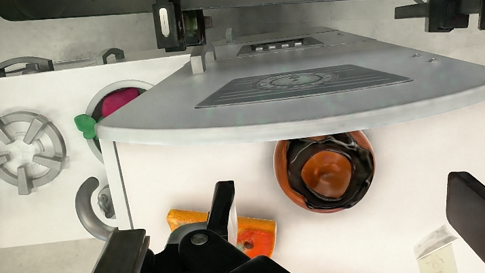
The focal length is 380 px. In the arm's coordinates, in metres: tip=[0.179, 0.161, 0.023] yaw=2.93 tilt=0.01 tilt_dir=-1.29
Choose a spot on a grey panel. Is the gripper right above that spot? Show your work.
Grey panel: at (349, 69)
Spot straight below the gripper: (319, 146)
Gap right in the picture: about 0.037 m
Gap up in the picture: about 0.028 m
Picture right, in the arm's axes = (cos(yaw), sin(yaw)) = (cos(2.93), sin(2.93)) = (-0.978, 0.210)
Picture up, in the arm's axes = (-sin(yaw), cos(yaw)) = (-0.210, -0.978)
Move = gap right * picture right + gap up * picture up = 0.037 * (-0.978, 0.210) + 0.028 * (-0.210, -0.978) = (-0.042, -0.020) m
New position = tip + move = (0.179, 0.161) + (-0.042, -0.020) = (0.137, 0.141) m
Length of the move = sqrt((-0.042)^2 + (-0.020)^2) = 0.047 m
Lined up (within 0.02 m)? 0.047 >= 0.02, so no
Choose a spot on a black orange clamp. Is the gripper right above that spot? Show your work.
Black orange clamp: at (168, 31)
Spot straight below the gripper: (319, 146)
Gap right in the picture: about -0.101 m
Gap up in the picture: about 0.063 m
Picture right, in the arm's axes = (cos(yaw), sin(yaw)) = (cos(2.93), sin(2.93)) = (-0.978, 0.210)
Picture up, in the arm's axes = (-sin(yaw), cos(yaw)) = (-0.210, -0.978)
Move = gap right * picture right + gap up * picture up = -0.101 * (-0.978, 0.210) + 0.063 * (-0.210, -0.978) = (0.086, -0.083) m
New position = tip + move = (0.179, 0.161) + (0.086, -0.083) = (0.265, 0.078) m
Length of the move = sqrt(0.086^2 + (-0.083)^2) = 0.120 m
Lined up (within 0.02 m)? 0.120 >= 0.02, so no
